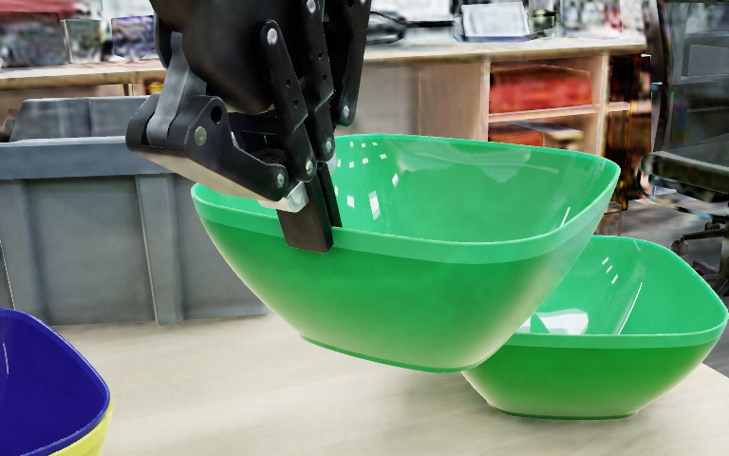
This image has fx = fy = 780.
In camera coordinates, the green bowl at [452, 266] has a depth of 315 millimetres.
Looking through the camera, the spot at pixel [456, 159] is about 504 millimetres away.
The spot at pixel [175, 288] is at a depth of 679 millimetres.
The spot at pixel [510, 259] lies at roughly 314 millimetres from the camera.
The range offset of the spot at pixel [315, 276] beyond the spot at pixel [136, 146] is 98 millimetres.
